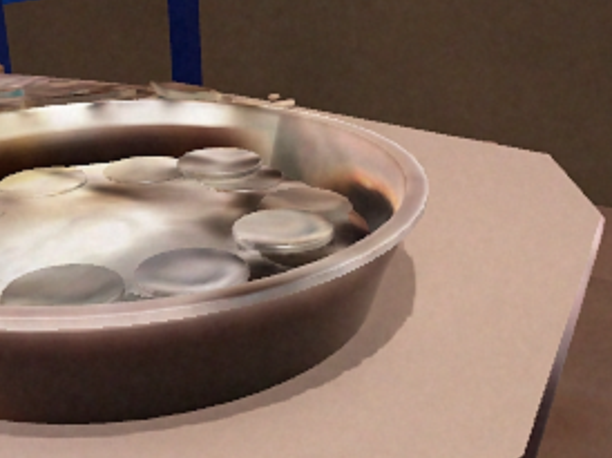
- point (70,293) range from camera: 7.4 inches
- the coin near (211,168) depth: 10.4 inches
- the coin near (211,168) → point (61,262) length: 2.5 inches
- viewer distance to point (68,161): 11.1 inches
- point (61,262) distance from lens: 8.3 inches
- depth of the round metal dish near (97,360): 6.5 inches
